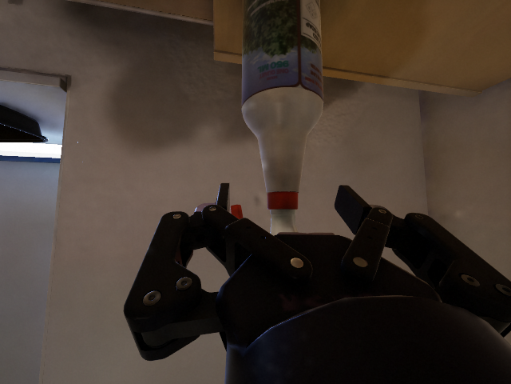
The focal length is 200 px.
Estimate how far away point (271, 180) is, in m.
0.196
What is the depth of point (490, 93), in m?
0.399
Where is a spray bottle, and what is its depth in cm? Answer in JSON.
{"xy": [289, 65], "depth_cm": 17.7}
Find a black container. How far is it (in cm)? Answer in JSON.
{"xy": [18, 125], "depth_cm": 41.4}
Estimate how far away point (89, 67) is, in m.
0.366
